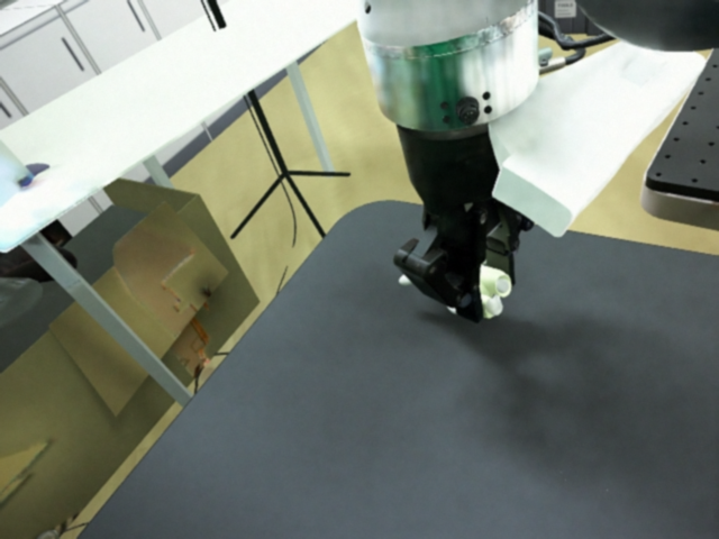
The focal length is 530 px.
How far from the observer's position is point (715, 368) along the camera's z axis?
0.368 meters

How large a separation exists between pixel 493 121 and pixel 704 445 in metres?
0.251

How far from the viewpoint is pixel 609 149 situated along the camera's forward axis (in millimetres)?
233

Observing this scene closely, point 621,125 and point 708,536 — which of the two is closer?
point 621,125

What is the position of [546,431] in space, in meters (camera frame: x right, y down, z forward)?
(0.130, 0.113, 0.367)

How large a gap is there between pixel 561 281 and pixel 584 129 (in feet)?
0.787

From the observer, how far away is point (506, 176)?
0.230m

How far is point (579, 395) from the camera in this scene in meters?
0.379

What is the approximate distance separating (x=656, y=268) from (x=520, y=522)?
24.2 centimetres

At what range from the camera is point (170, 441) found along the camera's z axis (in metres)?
0.442

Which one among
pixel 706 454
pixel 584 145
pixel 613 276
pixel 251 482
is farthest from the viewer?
pixel 613 276

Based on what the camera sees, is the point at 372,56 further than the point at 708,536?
No

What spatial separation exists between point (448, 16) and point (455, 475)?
28.6cm

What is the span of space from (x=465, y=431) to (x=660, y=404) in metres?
0.133

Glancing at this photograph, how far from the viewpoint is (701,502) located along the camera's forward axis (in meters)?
0.314

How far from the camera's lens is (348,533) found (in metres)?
0.353

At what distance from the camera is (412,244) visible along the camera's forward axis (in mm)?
335

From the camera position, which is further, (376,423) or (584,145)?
(376,423)

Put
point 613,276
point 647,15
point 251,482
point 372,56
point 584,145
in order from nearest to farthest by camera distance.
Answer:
point 647,15
point 584,145
point 372,56
point 251,482
point 613,276

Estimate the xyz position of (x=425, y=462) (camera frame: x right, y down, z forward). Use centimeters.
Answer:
(4.7, 13.7, 37.4)

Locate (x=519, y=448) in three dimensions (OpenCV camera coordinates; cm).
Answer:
(11.1, 12.4, 36.4)

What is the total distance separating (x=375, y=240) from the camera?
0.554 metres

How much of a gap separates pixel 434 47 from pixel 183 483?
0.362 metres
